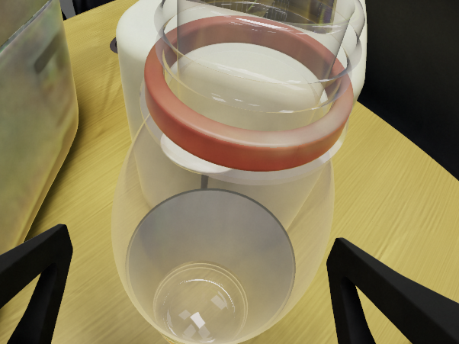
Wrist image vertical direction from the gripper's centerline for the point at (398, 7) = up
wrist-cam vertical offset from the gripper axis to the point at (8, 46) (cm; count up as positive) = +6.6
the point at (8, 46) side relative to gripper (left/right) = left
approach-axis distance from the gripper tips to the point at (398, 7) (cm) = 28.5
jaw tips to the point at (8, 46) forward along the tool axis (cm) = 7.6
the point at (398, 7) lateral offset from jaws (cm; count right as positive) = +24.2
